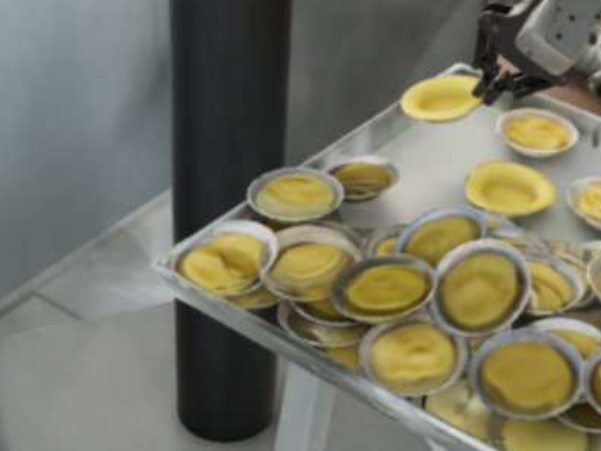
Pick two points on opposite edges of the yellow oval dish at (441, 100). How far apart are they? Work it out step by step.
Physical span ≈ 7.3 cm
Edges: (401, 100), (484, 100)
Span in pixels = 484 - 401 = 83 px
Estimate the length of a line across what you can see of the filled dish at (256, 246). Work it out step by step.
Physical span ≈ 4.5 cm
Edges: (219, 257), (277, 240)
Span in pixels = √((277 - 219)² + (257 - 240)²) = 60 px
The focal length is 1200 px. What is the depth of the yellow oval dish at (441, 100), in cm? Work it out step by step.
Depth = focal length × physical span / span in pixels = 1200 × 7.3 / 83 = 105.5 cm
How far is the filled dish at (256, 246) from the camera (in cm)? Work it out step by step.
Depth = focal length × physical span / span in pixels = 1200 × 4.5 / 60 = 90.0 cm
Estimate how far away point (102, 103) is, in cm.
214.6
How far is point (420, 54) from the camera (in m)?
1.73
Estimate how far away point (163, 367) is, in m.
1.62
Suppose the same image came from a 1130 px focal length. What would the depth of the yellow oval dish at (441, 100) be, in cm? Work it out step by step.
Depth = focal length × physical span / span in pixels = 1130 × 7.3 / 83 = 99.4 cm
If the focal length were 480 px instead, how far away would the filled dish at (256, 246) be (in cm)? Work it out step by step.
Depth = focal length × physical span / span in pixels = 480 × 4.5 / 60 = 36.0 cm
